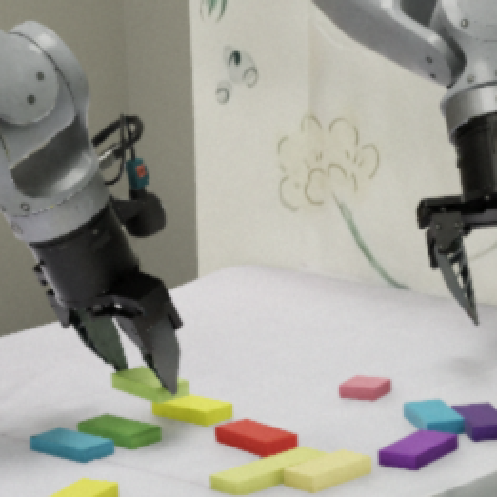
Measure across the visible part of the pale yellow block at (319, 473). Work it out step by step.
True span ≈ 6.6 cm
Edge pixels: (285, 485), (371, 457)
Span in the image = sqrt((371 - 285)^2 + (485 - 457)^2) = 90 px
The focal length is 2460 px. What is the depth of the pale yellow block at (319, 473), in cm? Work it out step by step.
Depth = focal length * true span / span in the image = 2460 * 6.6 / 90 = 180.4 cm
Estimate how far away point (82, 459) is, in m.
1.794
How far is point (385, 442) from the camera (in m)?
1.809
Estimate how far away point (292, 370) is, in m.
2.021
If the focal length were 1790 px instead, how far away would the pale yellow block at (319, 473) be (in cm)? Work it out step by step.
Depth = focal length * true span / span in the image = 1790 * 6.6 / 90 = 131.3 cm
